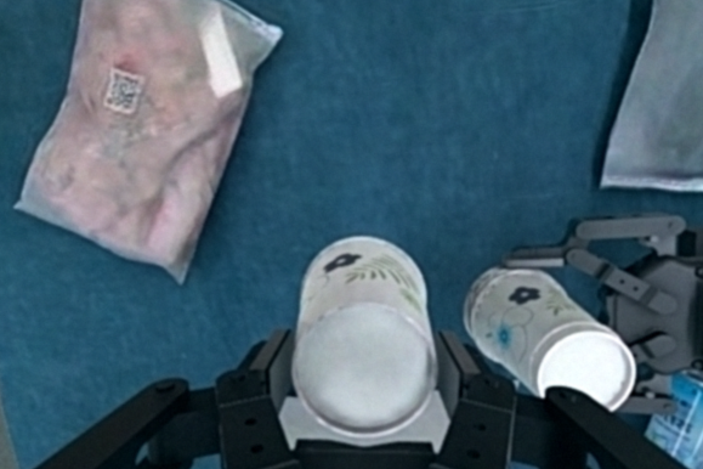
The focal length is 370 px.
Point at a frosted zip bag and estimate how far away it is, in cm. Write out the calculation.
Pixel: (97, 164)
Edges: (70, 78), (233, 143)
Apparent size = sqrt((233 - 70)^2 + (143 - 78)^2) = 175 px
Actual size ≈ 16.5 cm
Distance from the camera = focal length * actual size / apparent size = 370 * 16.5 / 175 = 34.9 cm
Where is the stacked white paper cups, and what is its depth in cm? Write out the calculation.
Pixel: (356, 301)
Edges: (293, 348), (429, 326)
Apparent size = sqrt((429 - 293)^2 + (348 - 326)^2) = 138 px
Actual size ≈ 5.0 cm
Distance from the camera = focal length * actual size / apparent size = 370 * 5.0 / 138 = 13.4 cm
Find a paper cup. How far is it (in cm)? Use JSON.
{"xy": [505, 308], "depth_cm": 23.7}
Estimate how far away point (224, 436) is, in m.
0.075
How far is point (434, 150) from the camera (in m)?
0.388
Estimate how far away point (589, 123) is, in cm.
37.9
